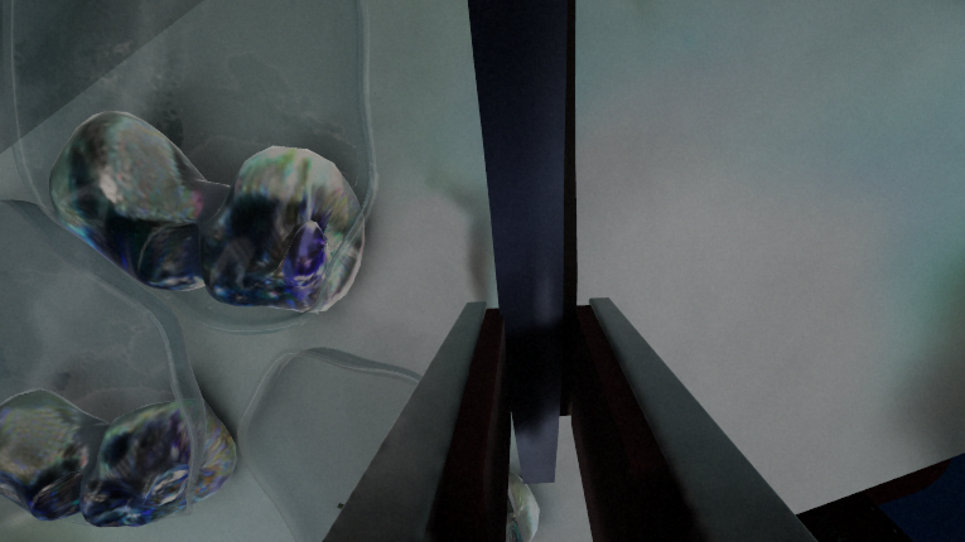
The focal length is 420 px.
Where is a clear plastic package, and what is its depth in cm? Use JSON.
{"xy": [150, 130], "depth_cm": 14.3}
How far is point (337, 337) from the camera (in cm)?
19.7
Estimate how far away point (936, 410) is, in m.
0.21
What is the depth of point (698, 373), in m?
0.20
